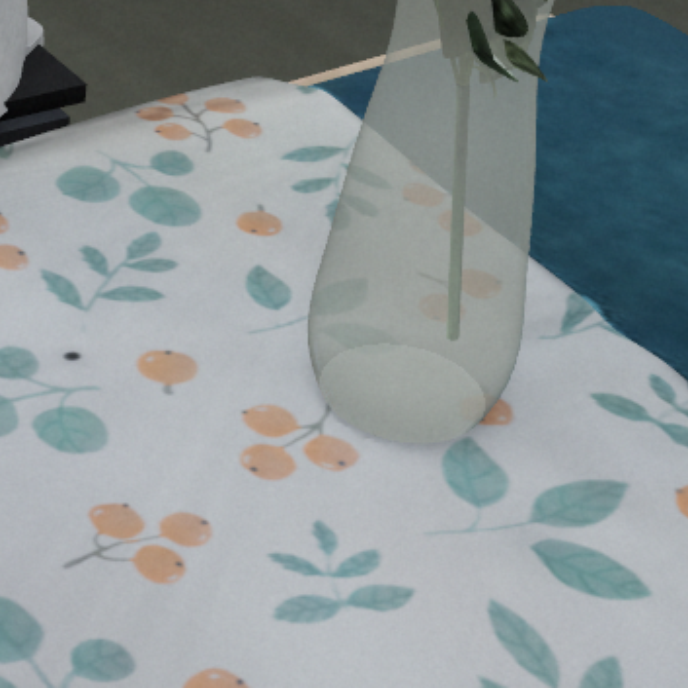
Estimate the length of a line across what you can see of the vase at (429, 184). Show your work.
Physical span ≈ 7.4 cm
Edges: (349, 166), (531, 207)
Span in the image = √((531 − 349)² + (207 − 166)²) = 187 px
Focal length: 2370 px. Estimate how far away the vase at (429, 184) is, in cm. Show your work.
Depth = focal length × physical span ÷ span in the image = 2370 × 7.4 ÷ 187 = 93.8 cm
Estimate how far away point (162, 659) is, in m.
0.853
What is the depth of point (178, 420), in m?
0.976
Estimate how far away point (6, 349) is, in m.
1.003
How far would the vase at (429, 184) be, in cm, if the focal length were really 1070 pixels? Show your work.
Depth = focal length × physical span ÷ span in the image = 1070 × 7.4 ÷ 187 = 42.3 cm
